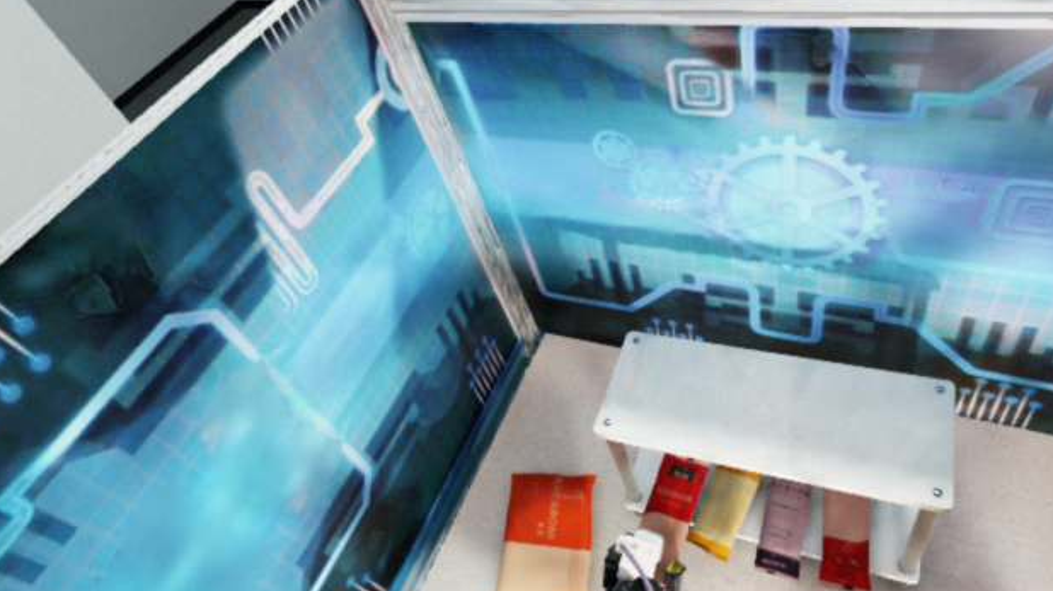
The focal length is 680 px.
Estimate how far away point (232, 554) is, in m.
0.966
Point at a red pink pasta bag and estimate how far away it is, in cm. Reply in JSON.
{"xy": [854, 561], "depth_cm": 110.5}
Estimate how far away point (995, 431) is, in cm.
128.2
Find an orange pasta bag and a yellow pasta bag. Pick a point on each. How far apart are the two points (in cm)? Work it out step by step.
Orange pasta bag: pixel (535, 578), depth: about 124.6 cm
Yellow pasta bag: pixel (726, 522), depth: about 118.7 cm
Gap in the image plane: about 35.7 cm
Depth gap = 124.6 - 118.7 = 5.9 cm
Straight-line distance = sqrt(gap in the image plane^2 + depth gap^2) = sqrt(35.7^2 + 5.9^2) = 36.2 cm
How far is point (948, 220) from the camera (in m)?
0.991
